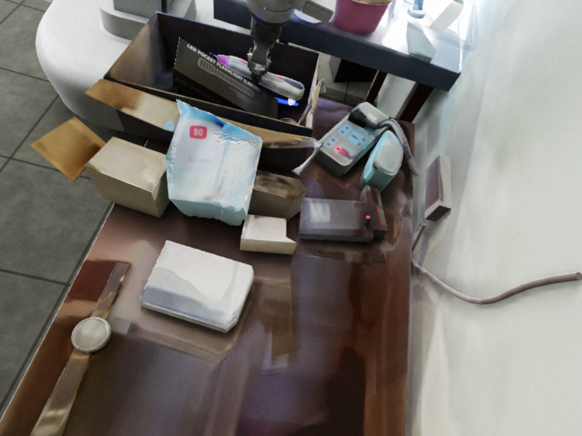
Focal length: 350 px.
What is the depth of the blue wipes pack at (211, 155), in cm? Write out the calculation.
Actual size ~ 16.5 cm
Opposite edges: (198, 217), (219, 118)
Apparent size = sqrt((219 - 198)**2 + (217 - 118)**2) = 101 px
Distance = focal length * actual size / apparent size = 350 * 16.5 / 101 = 57.2 cm
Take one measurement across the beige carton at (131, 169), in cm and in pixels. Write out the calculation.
Actual size ~ 10.6 cm
Opposite edges: (119, 204), (140, 145)
Apparent size = sqrt((140 - 119)**2 + (204 - 145)**2) = 63 px
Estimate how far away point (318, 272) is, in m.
0.609
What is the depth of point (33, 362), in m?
0.462
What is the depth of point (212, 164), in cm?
53.8
